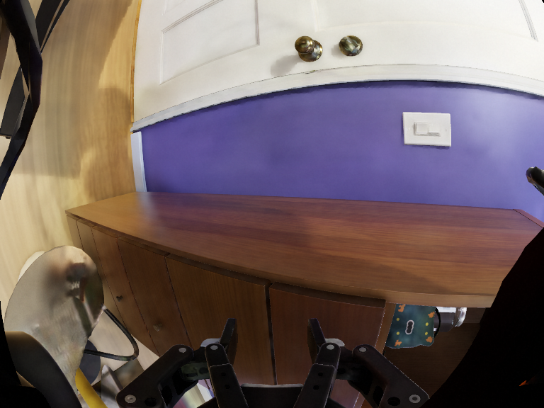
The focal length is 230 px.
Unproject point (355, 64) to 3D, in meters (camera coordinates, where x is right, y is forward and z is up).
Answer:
(0.213, 0.496, 0.356)

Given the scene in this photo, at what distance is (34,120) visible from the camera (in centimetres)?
52.4

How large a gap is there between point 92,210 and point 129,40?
892 millimetres

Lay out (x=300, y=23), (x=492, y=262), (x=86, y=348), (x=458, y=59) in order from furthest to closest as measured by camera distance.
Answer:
1. (x=86, y=348)
2. (x=300, y=23)
3. (x=458, y=59)
4. (x=492, y=262)

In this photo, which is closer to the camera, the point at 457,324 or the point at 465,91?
the point at 457,324

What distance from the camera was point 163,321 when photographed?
38.7 cm

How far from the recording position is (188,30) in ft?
2.349

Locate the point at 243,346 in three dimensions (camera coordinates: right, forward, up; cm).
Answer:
(-4.0, 28.5, -20.0)

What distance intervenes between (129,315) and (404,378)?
65.0 cm

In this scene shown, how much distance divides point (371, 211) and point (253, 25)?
0.667 m

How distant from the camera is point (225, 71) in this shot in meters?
0.672

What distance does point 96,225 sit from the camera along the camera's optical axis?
49.2 centimetres

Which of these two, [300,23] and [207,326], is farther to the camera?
[300,23]

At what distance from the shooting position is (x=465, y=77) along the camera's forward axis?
1.177ft

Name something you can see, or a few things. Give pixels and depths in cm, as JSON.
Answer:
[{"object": "dimmer switch", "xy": [436, 127], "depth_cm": 43.6}]

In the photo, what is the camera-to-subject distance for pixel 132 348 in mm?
949

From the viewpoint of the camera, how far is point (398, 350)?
0.455 meters

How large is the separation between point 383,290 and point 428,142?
43.7 centimetres
